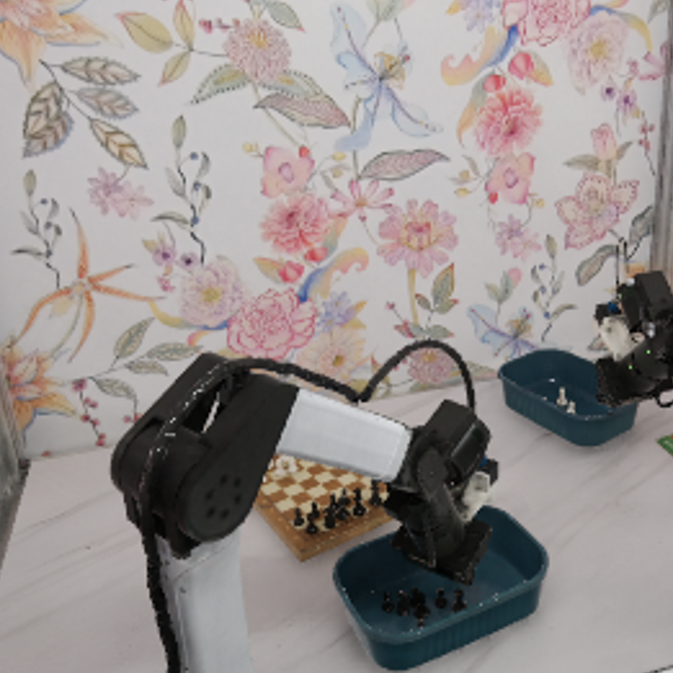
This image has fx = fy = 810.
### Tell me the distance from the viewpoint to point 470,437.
85.4 centimetres

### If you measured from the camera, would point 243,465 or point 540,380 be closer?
point 243,465

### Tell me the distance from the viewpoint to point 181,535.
58.7 centimetres

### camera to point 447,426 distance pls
84.3 centimetres

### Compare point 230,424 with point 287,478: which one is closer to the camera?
point 230,424

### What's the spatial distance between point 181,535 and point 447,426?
34.1 centimetres

